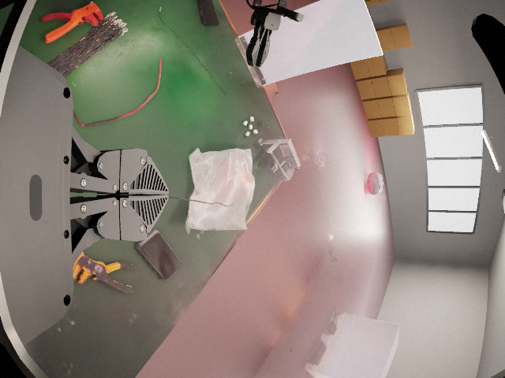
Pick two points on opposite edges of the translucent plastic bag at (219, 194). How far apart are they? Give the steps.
Real size ≈ 25.0 cm
Edges: (218, 230), (222, 150)
Size in the image = √((222 - 218)² + (230 - 150)²) = 80 px
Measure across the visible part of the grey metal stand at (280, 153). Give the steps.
Real size ≈ 15.7 cm
Edges: (273, 138), (291, 176)
Size in the image = √((291 - 273)² + (176 - 138)²) = 42 px
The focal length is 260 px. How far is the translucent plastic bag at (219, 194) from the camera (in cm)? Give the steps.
Depth = focal length × real size / size in the image = 260 × 25.0 / 80 = 81.2 cm
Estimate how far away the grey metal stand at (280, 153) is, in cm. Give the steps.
Depth = focal length × real size / size in the image = 260 × 15.7 / 42 = 97.2 cm
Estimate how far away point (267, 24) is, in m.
0.654
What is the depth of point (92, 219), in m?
0.109
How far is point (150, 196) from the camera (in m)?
0.169
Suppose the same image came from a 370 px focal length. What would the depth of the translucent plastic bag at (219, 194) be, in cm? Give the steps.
Depth = focal length × real size / size in the image = 370 × 25.0 / 80 = 115.6 cm
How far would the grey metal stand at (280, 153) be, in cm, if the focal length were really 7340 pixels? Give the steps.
Depth = focal length × real size / size in the image = 7340 × 15.7 / 42 = 2743.8 cm
